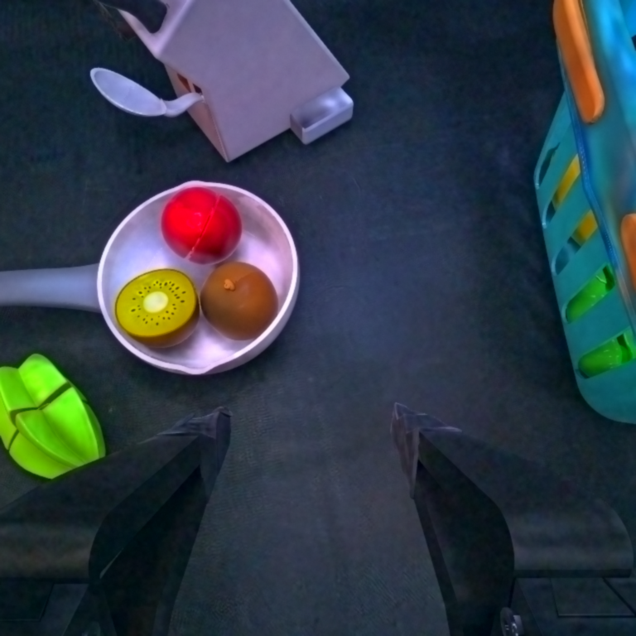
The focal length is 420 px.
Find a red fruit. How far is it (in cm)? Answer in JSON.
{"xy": [181, 213], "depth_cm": 23.4}
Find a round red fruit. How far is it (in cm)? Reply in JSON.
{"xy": [209, 246], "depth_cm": 24.0}
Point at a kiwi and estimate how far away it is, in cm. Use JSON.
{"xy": [151, 313], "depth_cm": 23.6}
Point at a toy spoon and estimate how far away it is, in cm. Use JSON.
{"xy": [125, 93], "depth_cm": 22.7}
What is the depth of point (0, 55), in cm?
34.2
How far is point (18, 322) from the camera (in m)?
0.269
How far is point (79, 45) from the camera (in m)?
0.345
